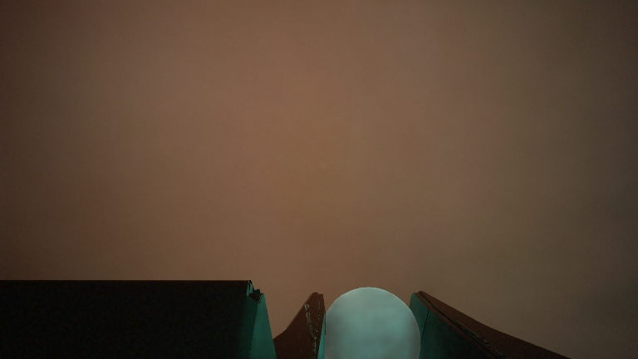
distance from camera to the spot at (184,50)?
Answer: approximately 6.0 inches
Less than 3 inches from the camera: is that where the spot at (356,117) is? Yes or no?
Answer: no
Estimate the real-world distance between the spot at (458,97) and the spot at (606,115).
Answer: approximately 1.8 inches
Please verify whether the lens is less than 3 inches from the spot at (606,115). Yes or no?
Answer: no
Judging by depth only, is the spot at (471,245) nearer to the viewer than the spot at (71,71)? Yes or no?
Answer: no
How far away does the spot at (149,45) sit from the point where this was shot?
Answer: approximately 6.0 inches
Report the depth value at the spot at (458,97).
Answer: approximately 6.2 inches
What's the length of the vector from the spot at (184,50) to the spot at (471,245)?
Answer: approximately 4.6 inches
